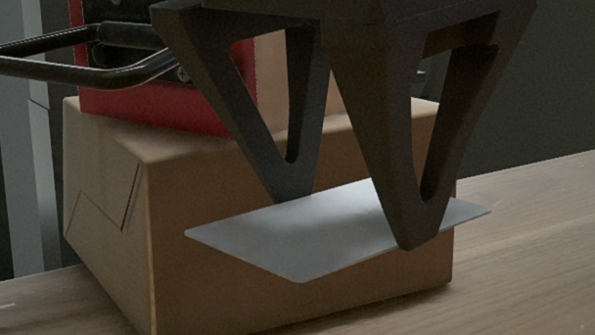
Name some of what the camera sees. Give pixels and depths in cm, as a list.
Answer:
- white card (340, 227): 26.5 cm

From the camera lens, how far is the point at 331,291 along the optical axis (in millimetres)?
397

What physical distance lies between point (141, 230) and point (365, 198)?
112 mm

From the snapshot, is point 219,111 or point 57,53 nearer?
point 219,111

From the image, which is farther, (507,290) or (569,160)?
(569,160)

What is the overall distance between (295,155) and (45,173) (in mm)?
672

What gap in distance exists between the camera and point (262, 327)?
0.384 m

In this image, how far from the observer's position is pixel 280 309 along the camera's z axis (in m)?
0.386

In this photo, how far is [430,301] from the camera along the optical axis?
41.6 cm

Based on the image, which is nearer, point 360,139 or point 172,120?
point 360,139

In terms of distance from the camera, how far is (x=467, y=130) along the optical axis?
0.246m

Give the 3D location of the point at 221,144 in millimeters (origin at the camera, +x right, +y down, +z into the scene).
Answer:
(-32, -10, 362)

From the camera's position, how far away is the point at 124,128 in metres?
0.395

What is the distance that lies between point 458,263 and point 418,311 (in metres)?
0.067

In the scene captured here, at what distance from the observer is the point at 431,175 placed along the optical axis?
248mm

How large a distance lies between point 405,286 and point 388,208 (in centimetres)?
18.6

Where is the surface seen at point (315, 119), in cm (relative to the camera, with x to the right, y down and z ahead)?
(0.6, -1.6, 29.3)

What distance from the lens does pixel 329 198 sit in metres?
0.294
